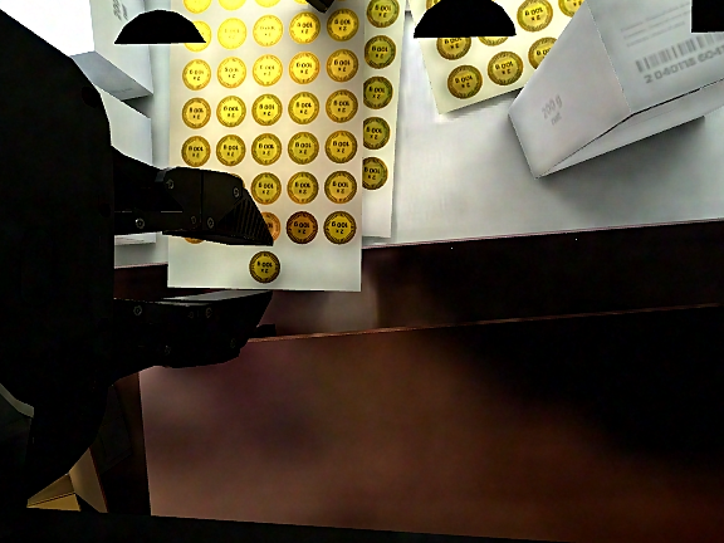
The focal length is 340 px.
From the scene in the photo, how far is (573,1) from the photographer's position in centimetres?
20.6

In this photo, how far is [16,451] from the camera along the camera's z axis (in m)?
0.016

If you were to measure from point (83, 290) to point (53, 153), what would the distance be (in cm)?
2.6

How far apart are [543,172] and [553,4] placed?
0.350 feet

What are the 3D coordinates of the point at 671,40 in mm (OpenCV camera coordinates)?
(111, -83, 123)

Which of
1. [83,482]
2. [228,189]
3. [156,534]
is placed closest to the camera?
[156,534]

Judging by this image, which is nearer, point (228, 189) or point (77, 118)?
point (77, 118)

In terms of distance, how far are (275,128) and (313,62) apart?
49 millimetres

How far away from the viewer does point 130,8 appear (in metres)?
0.221

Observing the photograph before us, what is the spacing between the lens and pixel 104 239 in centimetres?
7.1

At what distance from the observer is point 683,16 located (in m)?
0.122

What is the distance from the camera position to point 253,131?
0.224m

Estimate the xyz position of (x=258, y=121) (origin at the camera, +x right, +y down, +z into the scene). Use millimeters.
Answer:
(-70, -101, 224)

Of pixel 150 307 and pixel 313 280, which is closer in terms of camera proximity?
pixel 150 307

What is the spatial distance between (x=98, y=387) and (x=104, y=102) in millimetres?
204

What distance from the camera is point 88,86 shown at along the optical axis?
0.066m

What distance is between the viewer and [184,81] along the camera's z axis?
229mm

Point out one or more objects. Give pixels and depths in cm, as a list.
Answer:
- sticker sheet (387, 64): 21.6 cm
